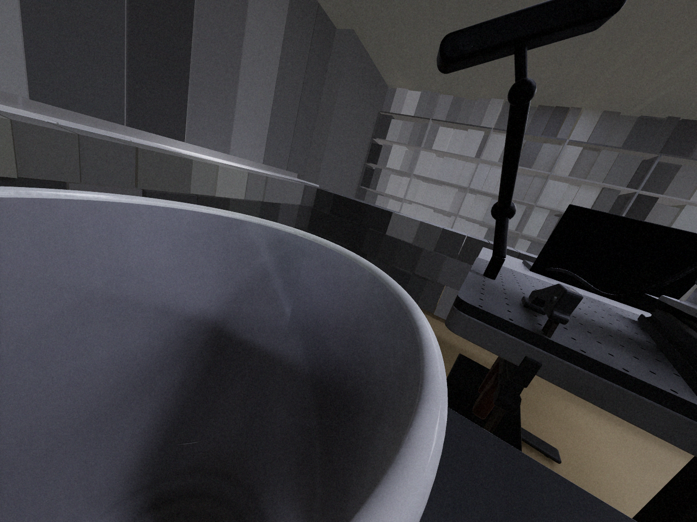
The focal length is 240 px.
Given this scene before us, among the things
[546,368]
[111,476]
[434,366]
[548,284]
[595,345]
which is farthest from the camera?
[548,284]

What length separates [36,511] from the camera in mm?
63

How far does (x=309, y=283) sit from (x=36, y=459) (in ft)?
0.262

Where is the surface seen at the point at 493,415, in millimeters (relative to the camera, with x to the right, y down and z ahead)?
(170, 181, 282)

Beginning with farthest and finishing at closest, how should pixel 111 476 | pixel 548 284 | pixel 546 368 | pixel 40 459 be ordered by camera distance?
pixel 548 284, pixel 546 368, pixel 111 476, pixel 40 459

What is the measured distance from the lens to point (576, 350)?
224mm

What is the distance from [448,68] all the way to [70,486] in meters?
0.418

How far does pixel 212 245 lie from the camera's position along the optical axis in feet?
0.247

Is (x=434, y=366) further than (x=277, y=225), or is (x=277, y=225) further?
(x=277, y=225)

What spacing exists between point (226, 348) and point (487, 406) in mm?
365

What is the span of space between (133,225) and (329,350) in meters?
0.063

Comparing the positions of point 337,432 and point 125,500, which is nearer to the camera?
point 337,432

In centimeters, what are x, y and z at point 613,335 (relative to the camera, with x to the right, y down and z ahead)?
(34.1, 9.6, 31.0)

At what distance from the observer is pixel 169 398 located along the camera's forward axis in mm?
86

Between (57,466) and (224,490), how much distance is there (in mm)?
61

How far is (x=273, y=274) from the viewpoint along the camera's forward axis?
81 mm

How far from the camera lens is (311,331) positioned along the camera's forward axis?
0.079 meters

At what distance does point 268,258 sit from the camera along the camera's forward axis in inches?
3.13

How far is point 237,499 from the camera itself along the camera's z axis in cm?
10.0

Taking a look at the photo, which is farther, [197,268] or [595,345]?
[595,345]

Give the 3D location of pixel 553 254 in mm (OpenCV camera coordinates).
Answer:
(681, -21, 800)

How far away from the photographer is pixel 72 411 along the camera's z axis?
6.5cm

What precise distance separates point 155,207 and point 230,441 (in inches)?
3.73
